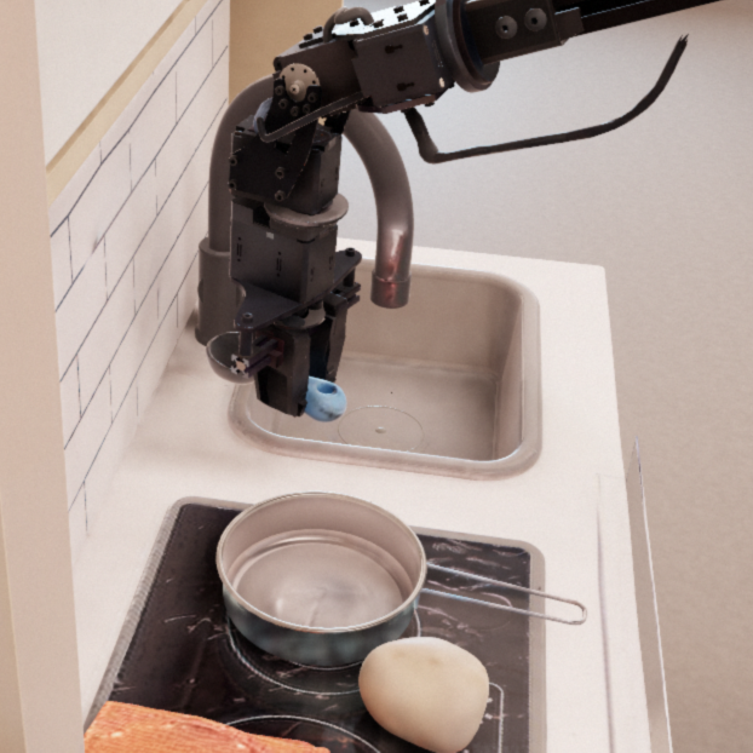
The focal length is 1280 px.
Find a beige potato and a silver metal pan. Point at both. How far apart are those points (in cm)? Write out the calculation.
Beige potato: pixel (414, 706), depth ~ 52.7 cm
Silver metal pan: pixel (281, 596), depth ~ 61.9 cm
Difference in the image plane ~ 6.0 cm
Depth difference = 61.9 - 52.7 = 9.2 cm
Distance = sqrt(difference in the image plane**2 + depth difference**2) = sqrt(6.0**2 + 9.2**2) = 11.0 cm
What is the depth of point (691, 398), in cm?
195.4
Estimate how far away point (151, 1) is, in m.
0.416
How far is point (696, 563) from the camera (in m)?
1.631
